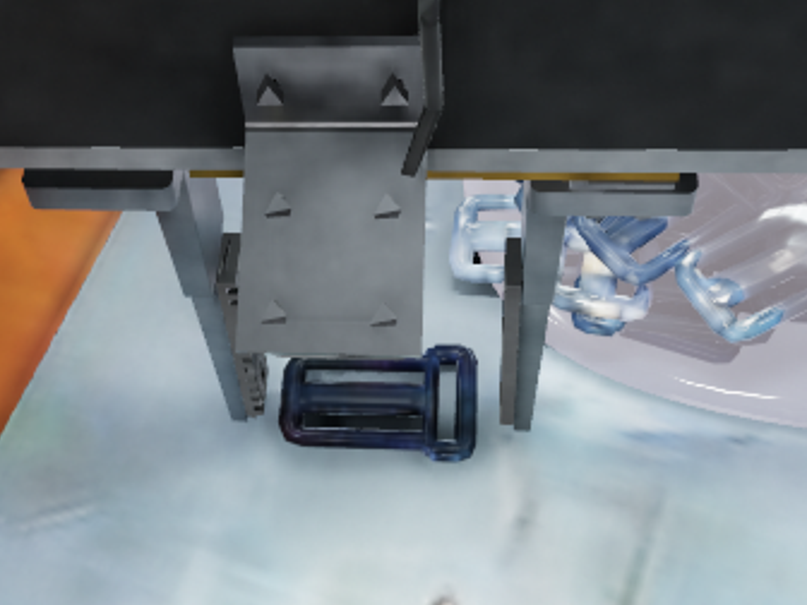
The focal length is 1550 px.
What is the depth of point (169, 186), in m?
0.257
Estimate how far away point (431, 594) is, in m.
0.323
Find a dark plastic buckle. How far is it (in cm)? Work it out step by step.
Position in the image: (299, 392)
Edges: (281, 403), (477, 403)
Size in pixels = 477 - 281 = 196 px
Physical size ~ 4.3 cm
Depth = focal length * physical size / size in pixels = 1550 * 4.3 / 196 = 34.0 cm
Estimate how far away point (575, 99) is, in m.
0.223
